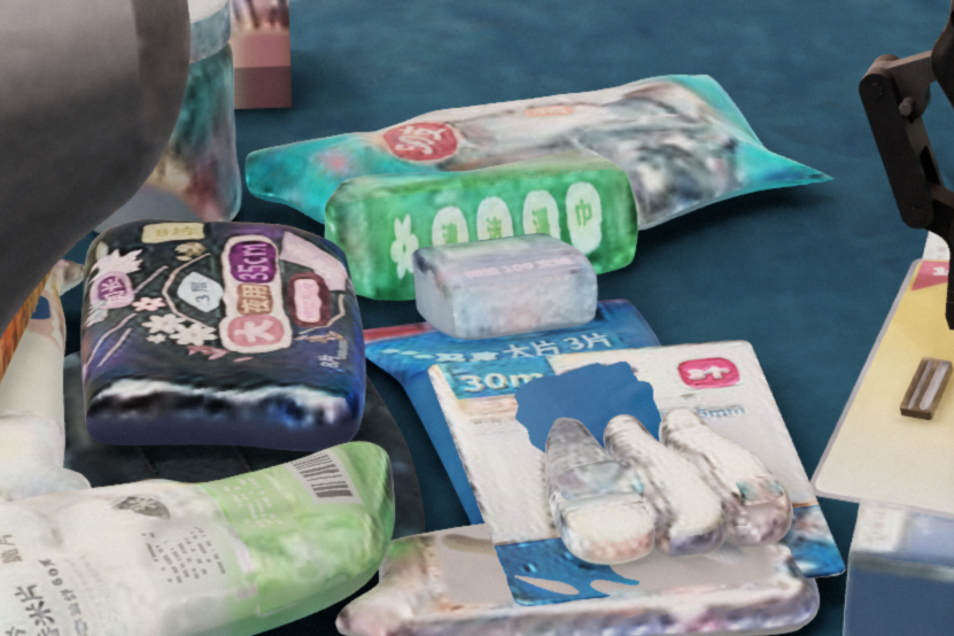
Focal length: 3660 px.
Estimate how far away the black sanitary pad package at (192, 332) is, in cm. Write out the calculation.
Physical span ≈ 11.1 cm
Endpoints: (80, 329), (363, 339)
Span in pixels = √((363 - 80)² + (339 - 329)²) = 283 px
Distance = focal length × physical span / span in pixels = 3660 × 11.1 / 283 = 143.6 cm
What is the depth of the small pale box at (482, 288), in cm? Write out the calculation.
Physical span ≈ 7.7 cm
Endpoints: (415, 297), (595, 275)
Span in pixels = √((595 - 415)² + (297 - 275)²) = 181 px
Distance = focal length × physical span / span in pixels = 3660 × 7.7 / 181 = 155.7 cm
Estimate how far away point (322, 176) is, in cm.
153.7
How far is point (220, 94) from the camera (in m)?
1.538
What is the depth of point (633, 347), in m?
1.457
